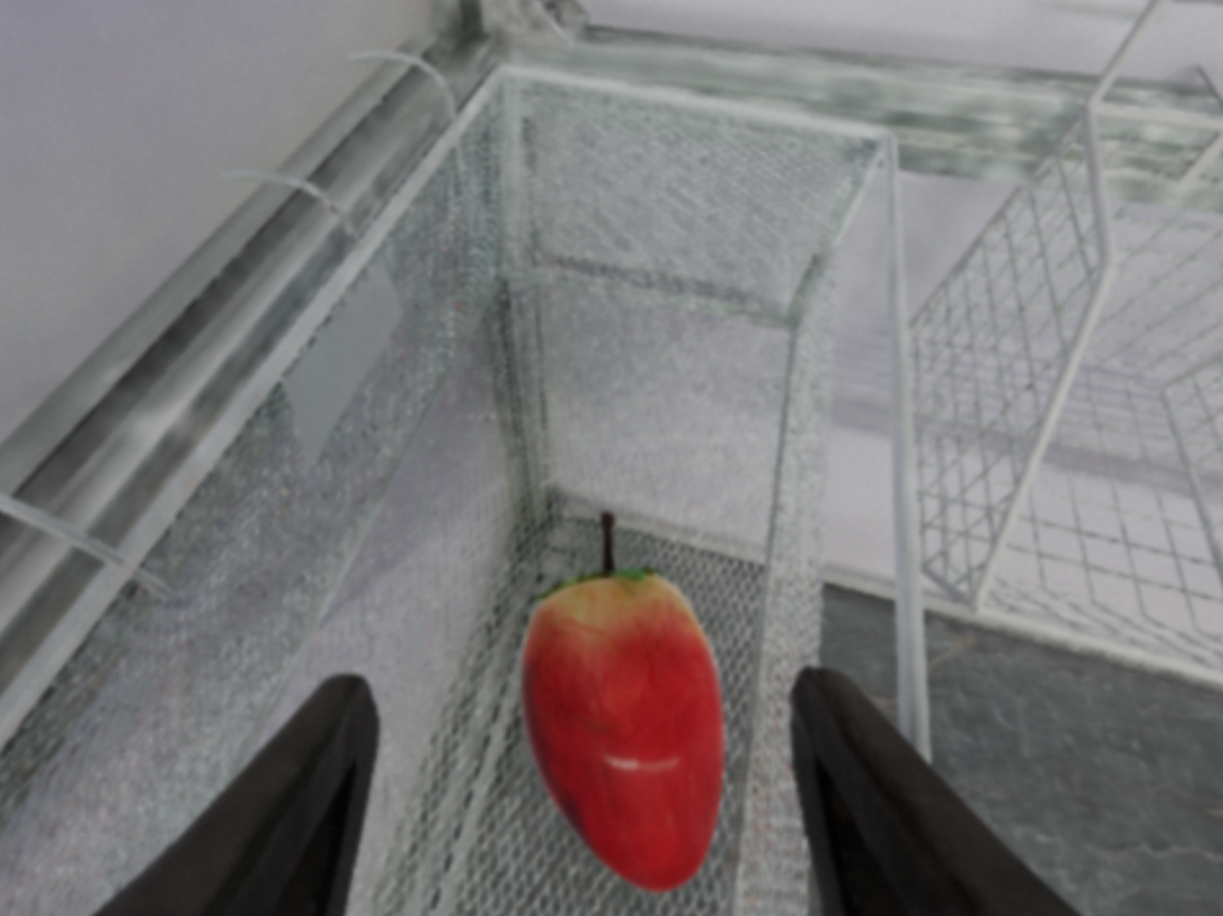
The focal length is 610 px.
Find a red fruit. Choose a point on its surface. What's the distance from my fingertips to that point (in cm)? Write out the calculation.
Where the fingertips would meet: at (579, 711), depth: about 9.3 cm
Red fruit: at (615, 783), depth: about 14.6 cm
Forward = object depth - fingertip depth = 14.6 - 9.3 = 5.3 cm
Right of the fingertips: about 1.0 cm
Down from the fingertips: about 4.5 cm
Distance = sqrt(forward^2 + right^2 + down^2) = sqrt(5.3^2 + 1.0^2 + 4.5^2) = 7.0 cm
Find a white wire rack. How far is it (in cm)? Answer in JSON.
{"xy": [1084, 119], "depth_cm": 18.4}
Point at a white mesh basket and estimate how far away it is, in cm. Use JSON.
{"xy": [313, 393], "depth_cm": 15.2}
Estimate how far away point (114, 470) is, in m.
0.114
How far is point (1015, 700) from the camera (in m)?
0.438
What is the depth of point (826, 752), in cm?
8.2
